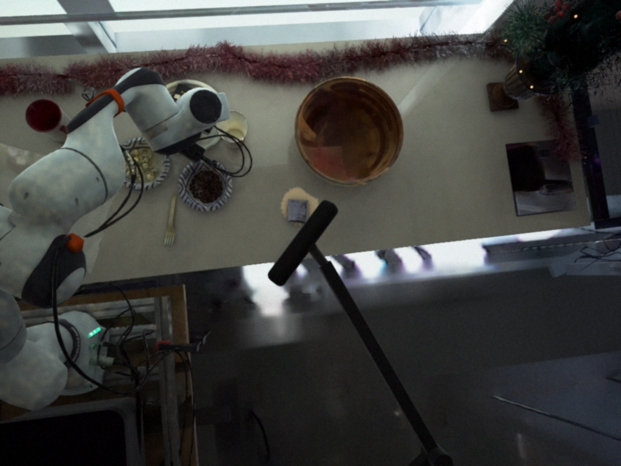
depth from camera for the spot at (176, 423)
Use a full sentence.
The camera sees the spot at (176, 423) at a depth of 1.22m.
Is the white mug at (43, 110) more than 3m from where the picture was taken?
no
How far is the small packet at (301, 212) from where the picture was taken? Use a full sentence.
Looking through the camera, the small packet at (301, 212) is about 1.25m away.
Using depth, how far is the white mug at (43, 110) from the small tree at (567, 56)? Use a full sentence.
The estimated distance from the small tree at (567, 56) to the white mug at (43, 110) is 1.33m.
